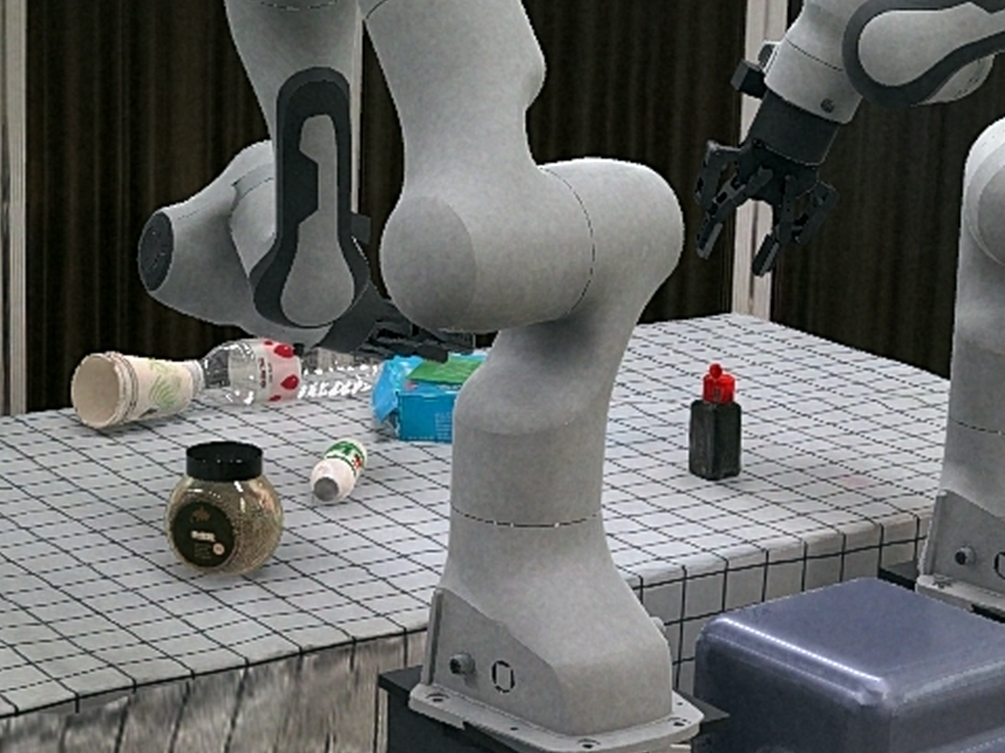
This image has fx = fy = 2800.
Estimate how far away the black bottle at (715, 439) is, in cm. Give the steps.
Actual span ≈ 8.8 cm
Edges: (715, 386), (715, 481)
Apparent span = 481 − 386 = 95 px
Distance from the camera = focal length × actual span / apparent span = 2800 × 8.8 / 95 = 259.4 cm
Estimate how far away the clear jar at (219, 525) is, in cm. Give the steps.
Actual span ≈ 9.4 cm
Edges: (165, 525), (282, 525)
Apparent span = 282 − 165 = 117 px
Distance from the camera = focal length × actual span / apparent span = 2800 × 9.4 / 117 = 225.0 cm
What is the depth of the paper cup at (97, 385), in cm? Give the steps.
Actual span ≈ 7.2 cm
Edges: (97, 353), (97, 428)
Apparent span = 428 − 353 = 75 px
Distance from the camera = focal length × actual span / apparent span = 2800 × 7.2 / 75 = 268.8 cm
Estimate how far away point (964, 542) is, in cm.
230.4
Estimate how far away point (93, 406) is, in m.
2.698
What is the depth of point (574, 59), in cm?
342.7
